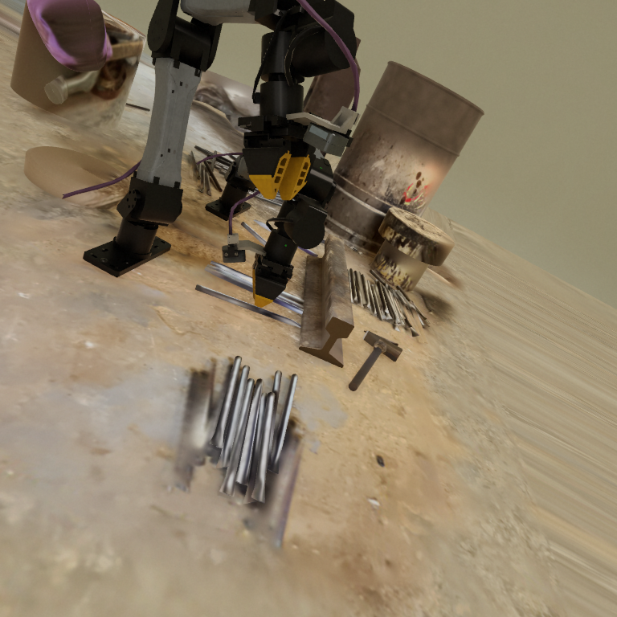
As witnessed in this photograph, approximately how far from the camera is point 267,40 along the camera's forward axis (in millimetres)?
622

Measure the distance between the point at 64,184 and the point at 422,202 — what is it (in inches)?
42.26

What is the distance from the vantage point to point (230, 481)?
57.2cm

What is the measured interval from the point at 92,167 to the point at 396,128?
873mm

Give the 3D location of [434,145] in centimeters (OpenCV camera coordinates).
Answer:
(37.9, -49.3, 151.2)

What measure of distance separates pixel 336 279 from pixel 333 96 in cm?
92.9

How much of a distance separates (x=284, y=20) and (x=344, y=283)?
54.6cm

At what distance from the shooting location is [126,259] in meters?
0.879

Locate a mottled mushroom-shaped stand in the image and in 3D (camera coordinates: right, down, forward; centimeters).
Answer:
[397,257], at (26.2, -15.1, 147.9)

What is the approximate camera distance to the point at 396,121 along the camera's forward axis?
150.0 cm

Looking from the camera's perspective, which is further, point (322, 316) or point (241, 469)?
point (322, 316)

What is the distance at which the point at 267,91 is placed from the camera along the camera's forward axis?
24.81 inches

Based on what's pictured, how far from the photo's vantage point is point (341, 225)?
5.385 ft

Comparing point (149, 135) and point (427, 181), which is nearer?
point (149, 135)

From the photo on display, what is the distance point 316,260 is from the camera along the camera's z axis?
1.342 metres

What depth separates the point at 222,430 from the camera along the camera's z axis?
634 mm

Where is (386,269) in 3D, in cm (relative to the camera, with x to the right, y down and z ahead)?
(23.5, -11.7, 150.1)

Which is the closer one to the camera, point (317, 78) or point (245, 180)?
point (245, 180)

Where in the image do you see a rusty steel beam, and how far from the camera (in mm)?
(333, 316), 889 mm
